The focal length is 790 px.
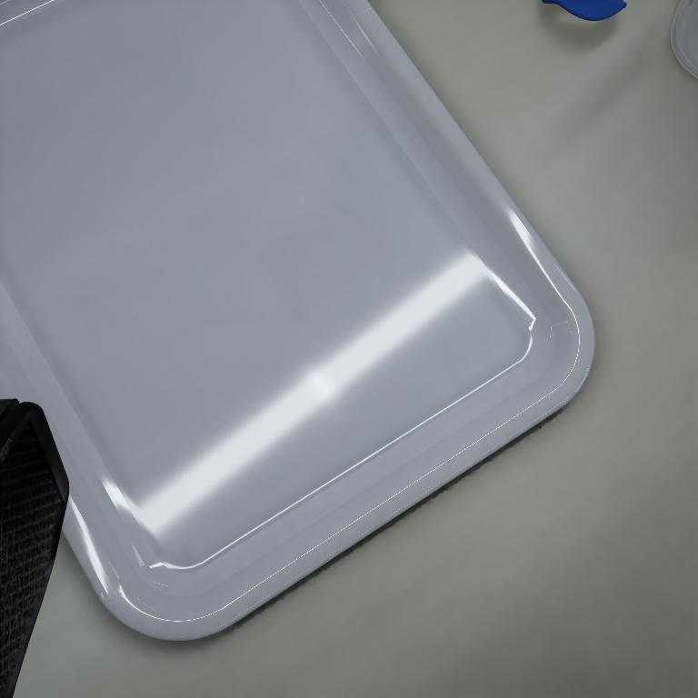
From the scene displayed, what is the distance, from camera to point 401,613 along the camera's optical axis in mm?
264

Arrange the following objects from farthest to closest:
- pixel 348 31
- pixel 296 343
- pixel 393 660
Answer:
1. pixel 348 31
2. pixel 296 343
3. pixel 393 660

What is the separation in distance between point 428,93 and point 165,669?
0.225 m

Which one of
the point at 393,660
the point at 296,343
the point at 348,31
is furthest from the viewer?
the point at 348,31

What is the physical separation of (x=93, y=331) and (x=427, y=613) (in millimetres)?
151

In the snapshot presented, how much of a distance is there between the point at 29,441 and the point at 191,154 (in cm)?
20.6

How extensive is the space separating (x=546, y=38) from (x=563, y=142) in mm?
47

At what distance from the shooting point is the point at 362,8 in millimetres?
307

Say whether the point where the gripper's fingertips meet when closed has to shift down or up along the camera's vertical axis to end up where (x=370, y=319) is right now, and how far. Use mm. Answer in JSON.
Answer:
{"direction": "up", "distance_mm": 26}

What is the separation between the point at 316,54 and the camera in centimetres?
31.2

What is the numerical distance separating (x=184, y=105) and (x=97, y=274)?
75 mm

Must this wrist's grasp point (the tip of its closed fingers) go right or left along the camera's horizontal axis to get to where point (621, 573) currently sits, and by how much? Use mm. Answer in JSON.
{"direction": "right", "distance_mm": 89}

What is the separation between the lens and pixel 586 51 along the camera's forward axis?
1.059 feet

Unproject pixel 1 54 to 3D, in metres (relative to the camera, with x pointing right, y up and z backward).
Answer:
(-0.134, 0.114, -0.304)

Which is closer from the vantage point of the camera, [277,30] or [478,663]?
[478,663]

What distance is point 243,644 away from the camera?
0.847ft

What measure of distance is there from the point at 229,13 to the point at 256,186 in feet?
0.251

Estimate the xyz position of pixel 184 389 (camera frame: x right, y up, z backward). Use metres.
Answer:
(-0.058, -0.014, -0.276)

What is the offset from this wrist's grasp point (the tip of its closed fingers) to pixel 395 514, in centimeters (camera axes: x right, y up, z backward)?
(1.0, -4.0, -14.2)

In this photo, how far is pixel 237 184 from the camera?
0.296 metres

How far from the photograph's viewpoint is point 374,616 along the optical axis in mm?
263

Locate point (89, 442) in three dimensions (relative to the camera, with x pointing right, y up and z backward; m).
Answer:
(-0.089, -0.032, -0.269)

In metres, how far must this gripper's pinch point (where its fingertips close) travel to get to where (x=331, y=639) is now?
0.164

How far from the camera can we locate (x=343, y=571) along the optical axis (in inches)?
10.47

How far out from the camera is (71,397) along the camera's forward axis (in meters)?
0.273

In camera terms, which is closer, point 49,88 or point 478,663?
point 478,663
